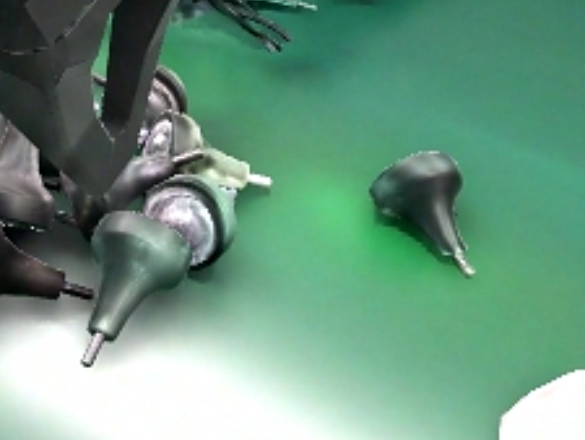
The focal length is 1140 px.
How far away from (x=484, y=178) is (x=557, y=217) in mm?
27

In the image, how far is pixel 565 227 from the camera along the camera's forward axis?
1.181 feet

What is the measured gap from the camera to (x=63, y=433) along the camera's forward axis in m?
0.274

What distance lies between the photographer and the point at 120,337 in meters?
0.300

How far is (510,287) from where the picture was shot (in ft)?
1.097

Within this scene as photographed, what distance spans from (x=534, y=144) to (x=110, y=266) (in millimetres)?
168

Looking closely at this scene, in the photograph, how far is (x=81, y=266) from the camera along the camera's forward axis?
319mm

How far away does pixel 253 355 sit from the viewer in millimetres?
301

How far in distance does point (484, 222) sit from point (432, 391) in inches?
3.00

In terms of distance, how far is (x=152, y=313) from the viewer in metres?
0.308

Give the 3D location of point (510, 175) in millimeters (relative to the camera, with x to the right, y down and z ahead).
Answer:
(73, -15, 378)

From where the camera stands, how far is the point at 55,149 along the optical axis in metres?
0.203

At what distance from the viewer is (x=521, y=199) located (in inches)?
14.52

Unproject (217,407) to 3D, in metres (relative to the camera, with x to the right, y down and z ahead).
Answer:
(-0.018, 0.046, 0.286)

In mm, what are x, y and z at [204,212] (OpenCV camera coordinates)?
(-24, -2, 313)
